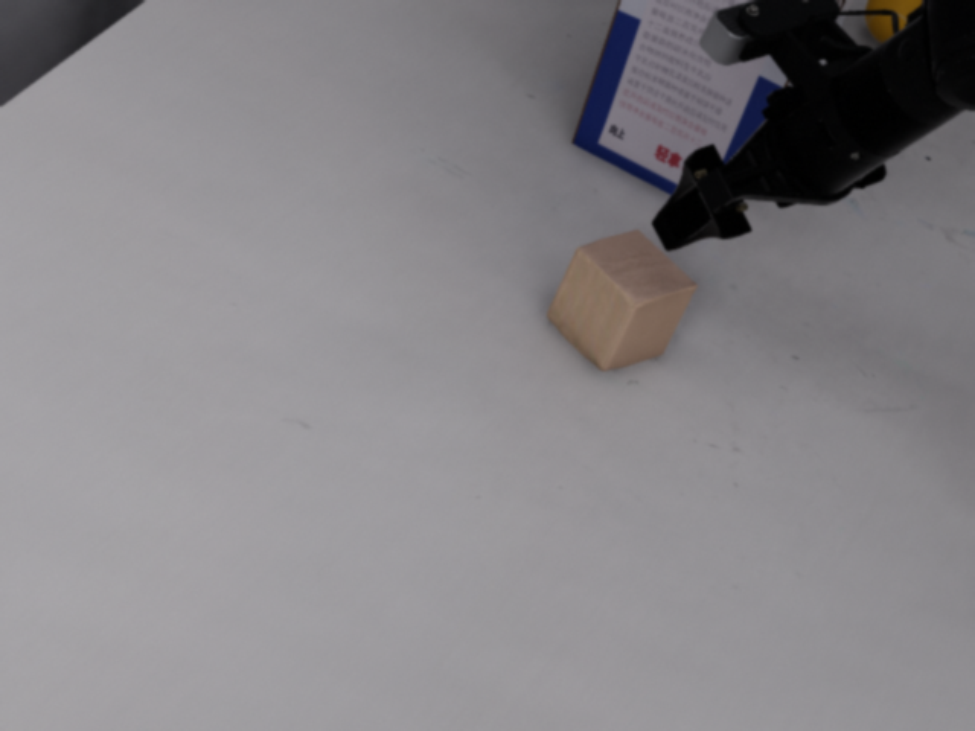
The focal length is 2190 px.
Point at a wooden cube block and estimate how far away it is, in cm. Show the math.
Pixel: (599, 294)
Edge pixels: (575, 348), (664, 253)
Span in pixels = √((664 - 575)² + (348 - 253)²) = 130 px
Real span ≈ 8.3 cm
Distance from the camera = focal length × real span / span in pixels = 2190 × 8.3 / 130 = 139.8 cm
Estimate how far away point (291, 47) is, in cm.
154.6
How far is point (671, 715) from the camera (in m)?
1.162
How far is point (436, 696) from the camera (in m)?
1.114
